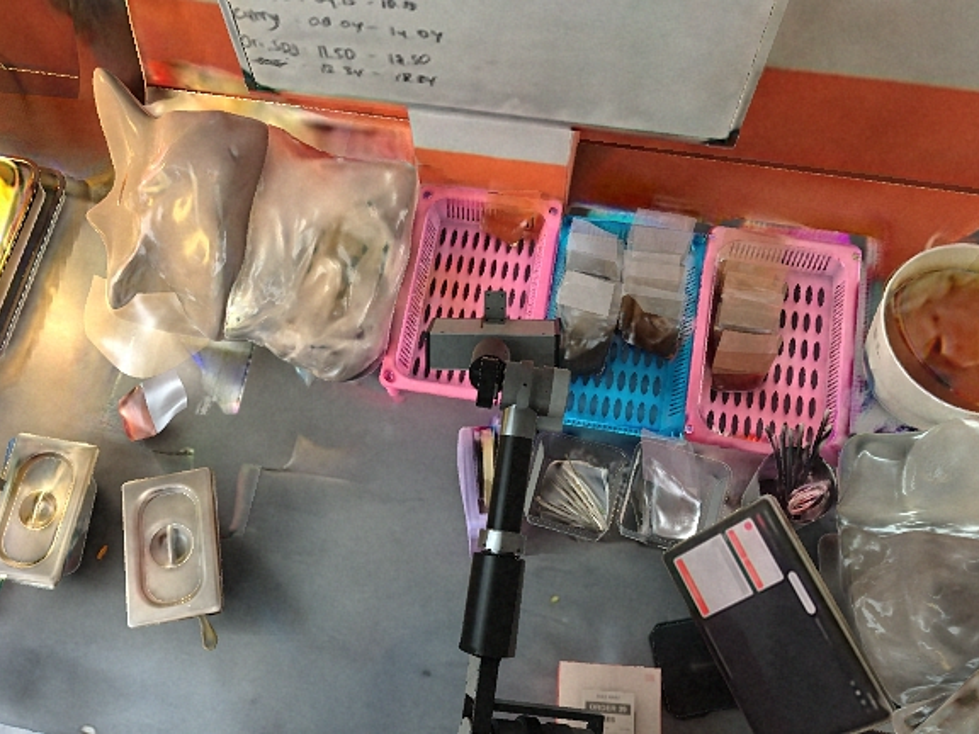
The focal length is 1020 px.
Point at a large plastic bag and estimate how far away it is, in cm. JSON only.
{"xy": [323, 228], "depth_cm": 131.2}
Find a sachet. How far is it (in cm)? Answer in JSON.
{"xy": [660, 245], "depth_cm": 136.6}
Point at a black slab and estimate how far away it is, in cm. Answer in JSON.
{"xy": [777, 670], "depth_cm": 111.8}
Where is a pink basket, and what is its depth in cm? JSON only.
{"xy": [390, 378], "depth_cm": 132.7}
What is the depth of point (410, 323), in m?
1.372
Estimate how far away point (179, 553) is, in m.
1.225
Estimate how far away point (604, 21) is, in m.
1.047
